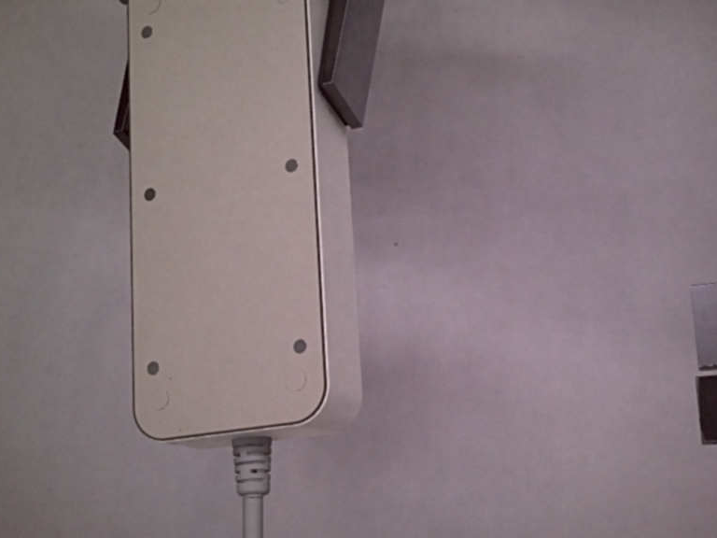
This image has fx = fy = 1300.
the white power strip at pixel (278, 174) z distance from camera (inches): 16
front-most of the grey power cord at pixel (254, 525), pixel (19, 486): grey power cord at pixel (254, 525)
pixel (200, 263) camera distance (inches): 16
pixel (653, 351) range from camera (inches): 23
range delta pixel (593, 72) minus pixel (217, 336) (inches): 9
